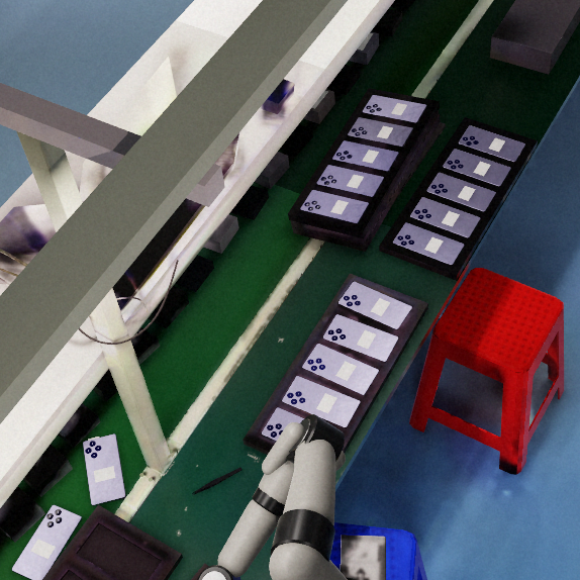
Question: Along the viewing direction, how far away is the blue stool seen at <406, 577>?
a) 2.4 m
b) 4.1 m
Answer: a) 2.4 m

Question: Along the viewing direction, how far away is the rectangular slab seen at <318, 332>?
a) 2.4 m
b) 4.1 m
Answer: a) 2.4 m

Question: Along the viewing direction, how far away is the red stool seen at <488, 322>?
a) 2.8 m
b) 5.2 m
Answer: a) 2.8 m

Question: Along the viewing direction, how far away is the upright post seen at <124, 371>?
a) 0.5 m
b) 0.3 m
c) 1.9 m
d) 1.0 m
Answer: c) 1.9 m

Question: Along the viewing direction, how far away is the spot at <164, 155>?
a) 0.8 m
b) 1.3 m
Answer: b) 1.3 m

